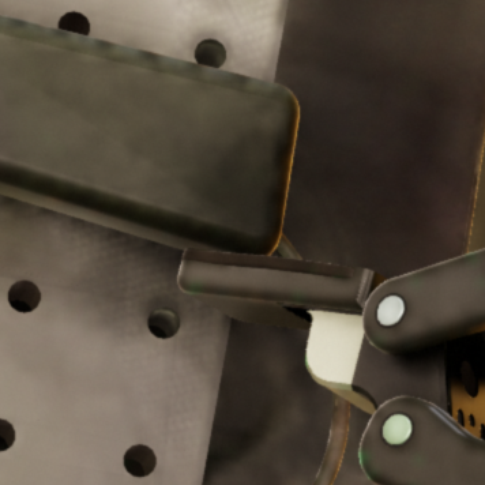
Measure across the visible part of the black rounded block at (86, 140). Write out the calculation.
Actual span ~ 3.1 cm
Edge pixels: (68, 214), (111, 42)
Span in pixels = sqrt((111 - 68)**2 + (214 - 42)**2) = 177 px
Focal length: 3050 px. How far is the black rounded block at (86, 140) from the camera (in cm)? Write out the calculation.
Distance = focal length * actual span / span in pixels = 3050 * 3.1 / 177 = 53.4 cm
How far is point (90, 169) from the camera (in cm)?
52.6
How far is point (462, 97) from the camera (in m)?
0.577
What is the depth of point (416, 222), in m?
0.571
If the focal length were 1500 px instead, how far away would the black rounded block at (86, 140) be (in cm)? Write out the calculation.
Distance = focal length * actual span / span in pixels = 1500 * 3.1 / 177 = 26.3 cm
